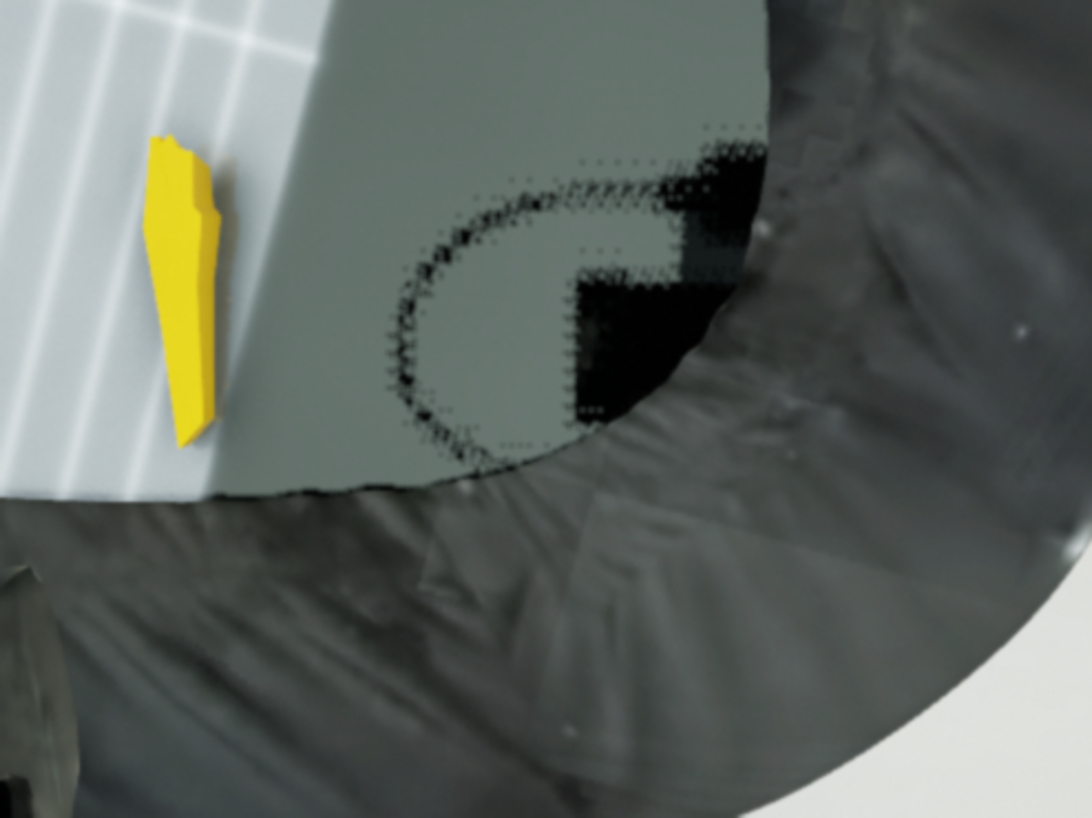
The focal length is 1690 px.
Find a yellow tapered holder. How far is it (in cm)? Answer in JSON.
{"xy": [173, 195], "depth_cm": 35.9}
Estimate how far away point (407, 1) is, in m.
0.37
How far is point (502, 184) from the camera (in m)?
0.37
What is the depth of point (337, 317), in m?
0.38
